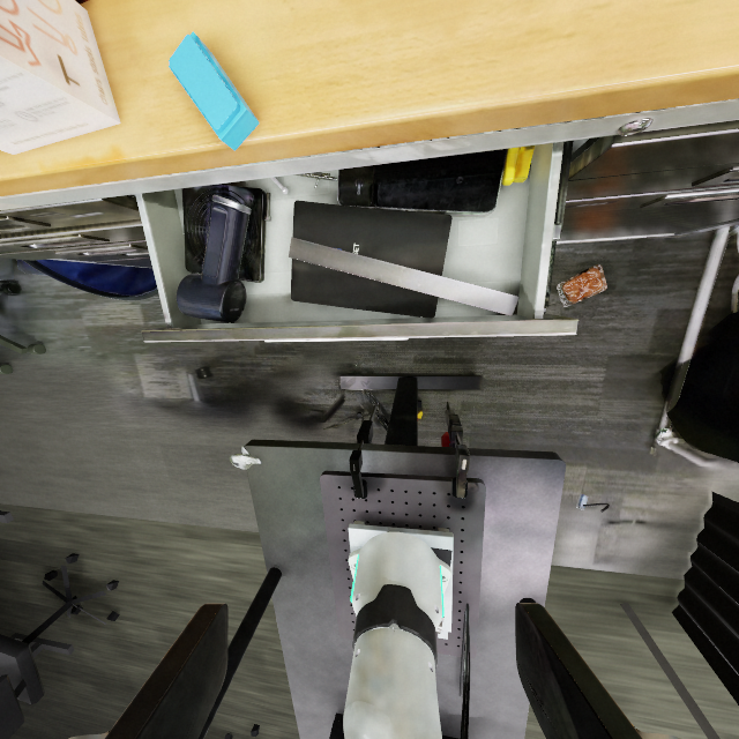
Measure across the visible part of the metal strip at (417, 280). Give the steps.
Physical size ≈ 30.5 cm
Edges: (289, 247), (516, 306)
Apparent size = sqrt((516 - 289)^2 + (306 - 247)^2) = 235 px
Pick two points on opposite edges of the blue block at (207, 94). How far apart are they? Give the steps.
Physical size ≈ 3.3 cm
Edges: (195, 103), (229, 79)
Apparent size = sqrt((229 - 195)^2 + (103 - 79)^2) = 42 px
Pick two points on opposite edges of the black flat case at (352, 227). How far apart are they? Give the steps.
Physical size ≈ 20.0 cm
Edges: (293, 217), (447, 245)
Apparent size = sqrt((447 - 293)^2 + (245 - 217)^2) = 157 px
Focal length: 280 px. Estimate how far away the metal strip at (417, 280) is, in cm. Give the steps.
Distance = focal length * physical size / apparent size = 280 * 30.5 / 235 = 36.3 cm
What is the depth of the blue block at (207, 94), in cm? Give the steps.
Distance = focal length * physical size / apparent size = 280 * 3.3 / 42 = 22.0 cm
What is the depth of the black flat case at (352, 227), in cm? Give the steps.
Distance = focal length * physical size / apparent size = 280 * 20.0 / 157 = 35.7 cm
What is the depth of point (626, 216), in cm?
58.4
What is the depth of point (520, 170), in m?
0.33
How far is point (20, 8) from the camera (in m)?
0.19
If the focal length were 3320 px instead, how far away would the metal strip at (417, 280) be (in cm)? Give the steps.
Distance = focal length * physical size / apparent size = 3320 * 30.5 / 235 = 430.9 cm
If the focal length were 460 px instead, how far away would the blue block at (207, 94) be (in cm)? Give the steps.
Distance = focal length * physical size / apparent size = 460 * 3.3 / 42 = 36.1 cm
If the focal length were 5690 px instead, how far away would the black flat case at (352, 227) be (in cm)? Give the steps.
Distance = focal length * physical size / apparent size = 5690 * 20.0 / 157 = 724.8 cm
